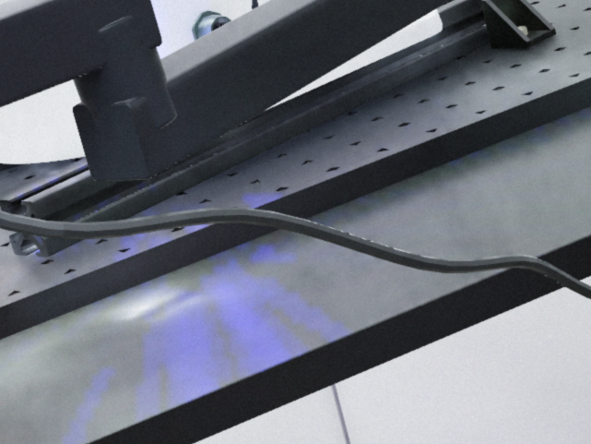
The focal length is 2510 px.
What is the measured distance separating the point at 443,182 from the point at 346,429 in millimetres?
1632

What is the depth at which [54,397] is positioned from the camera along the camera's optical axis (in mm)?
925

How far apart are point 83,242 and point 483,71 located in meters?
0.224

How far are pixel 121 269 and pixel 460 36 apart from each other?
27.2cm

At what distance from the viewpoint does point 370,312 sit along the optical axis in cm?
92.6

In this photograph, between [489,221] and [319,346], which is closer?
[319,346]

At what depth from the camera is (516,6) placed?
1221 millimetres

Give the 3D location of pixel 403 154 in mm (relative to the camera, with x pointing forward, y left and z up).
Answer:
(1082, -46, 29)

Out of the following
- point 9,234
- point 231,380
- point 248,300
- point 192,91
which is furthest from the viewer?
point 9,234

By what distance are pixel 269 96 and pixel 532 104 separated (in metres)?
0.475

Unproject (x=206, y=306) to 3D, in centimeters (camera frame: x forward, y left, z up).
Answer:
(98.5, 3.5, -3.3)

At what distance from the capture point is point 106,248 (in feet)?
3.453

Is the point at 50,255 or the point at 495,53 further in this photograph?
the point at 495,53

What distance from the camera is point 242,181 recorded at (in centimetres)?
110.1

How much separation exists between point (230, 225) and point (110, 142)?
437mm

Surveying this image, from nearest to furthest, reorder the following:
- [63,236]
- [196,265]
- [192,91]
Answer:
[63,236] < [192,91] < [196,265]

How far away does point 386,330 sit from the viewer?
0.914m

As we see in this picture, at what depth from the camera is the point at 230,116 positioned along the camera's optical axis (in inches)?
24.95

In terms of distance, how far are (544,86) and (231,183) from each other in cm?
14.8

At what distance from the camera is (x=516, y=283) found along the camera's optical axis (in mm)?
936

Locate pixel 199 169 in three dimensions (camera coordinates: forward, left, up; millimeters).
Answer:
(1114, 43, 23)

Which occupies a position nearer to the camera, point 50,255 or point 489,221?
point 489,221

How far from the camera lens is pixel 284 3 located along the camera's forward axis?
2.190ft
